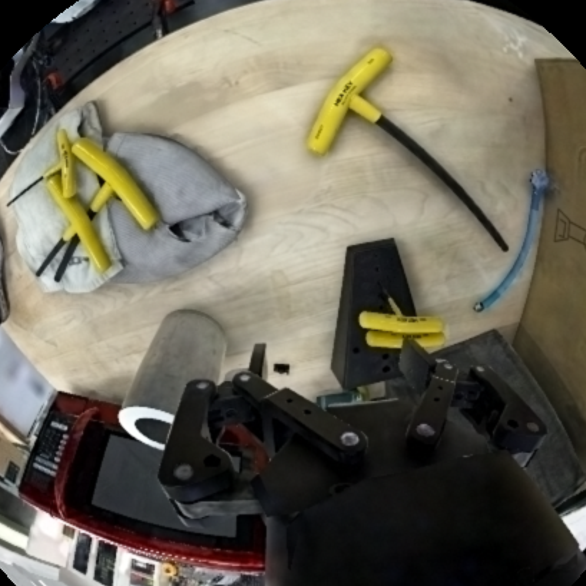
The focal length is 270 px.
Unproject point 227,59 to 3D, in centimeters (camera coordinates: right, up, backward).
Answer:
(-6.1, 22.3, -17.8)

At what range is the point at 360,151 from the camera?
234mm

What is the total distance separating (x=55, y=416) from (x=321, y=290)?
0.58 meters

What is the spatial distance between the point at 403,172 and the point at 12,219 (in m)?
0.53

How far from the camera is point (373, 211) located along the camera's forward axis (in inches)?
10.56

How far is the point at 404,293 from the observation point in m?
0.29

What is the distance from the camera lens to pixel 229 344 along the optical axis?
362 millimetres

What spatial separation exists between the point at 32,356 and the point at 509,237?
35.76 inches

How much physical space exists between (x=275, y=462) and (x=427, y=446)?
0.05 metres

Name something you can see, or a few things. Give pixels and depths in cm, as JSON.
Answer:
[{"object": "small yellow hex key", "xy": [68, 175], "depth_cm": 18.0}, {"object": "pale grey cloth", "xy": [36, 214], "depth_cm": 19.8}]

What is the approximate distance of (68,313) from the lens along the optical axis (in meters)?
0.32

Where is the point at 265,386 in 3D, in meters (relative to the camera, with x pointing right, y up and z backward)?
(-0.011, -0.038, -0.103)

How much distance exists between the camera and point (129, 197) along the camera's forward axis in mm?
210

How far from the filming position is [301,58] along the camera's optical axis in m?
0.18

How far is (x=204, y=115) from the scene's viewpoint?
0.21m

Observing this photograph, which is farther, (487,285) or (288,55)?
(487,285)

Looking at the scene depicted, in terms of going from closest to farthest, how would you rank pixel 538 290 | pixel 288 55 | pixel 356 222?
pixel 288 55 < pixel 356 222 < pixel 538 290
